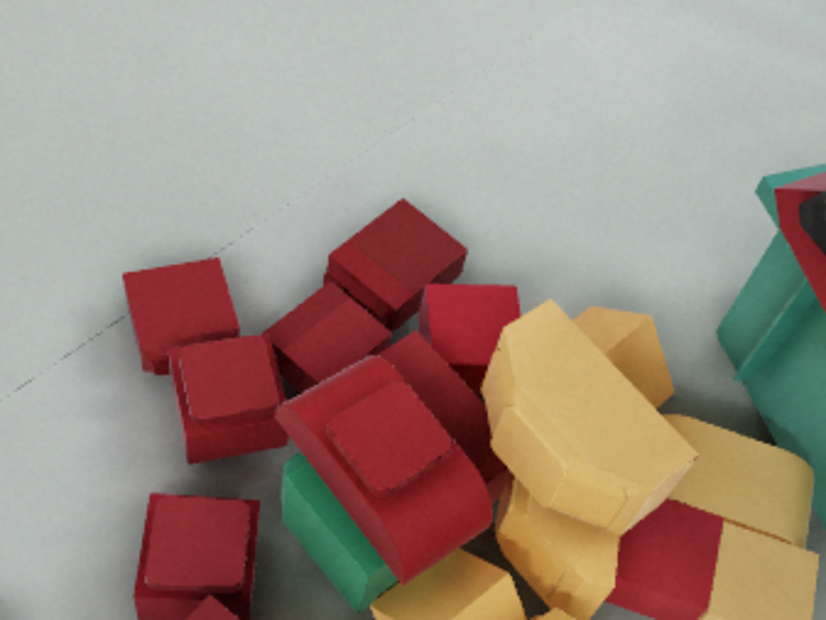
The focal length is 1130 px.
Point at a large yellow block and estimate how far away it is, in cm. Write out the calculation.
Pixel: (545, 437)
Edge pixels: (495, 348), (650, 511)
Apparent size = sqrt((650 - 495)^2 + (511 - 348)^2) = 225 px
True size: about 6.4 cm
Depth = focal length * true size / apparent size = 1130 * 6.4 / 225 = 32.1 cm
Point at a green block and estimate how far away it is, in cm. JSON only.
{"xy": [312, 501], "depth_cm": 32.1}
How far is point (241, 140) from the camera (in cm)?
42.8
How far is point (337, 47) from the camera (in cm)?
46.4
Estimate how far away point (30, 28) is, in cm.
43.8
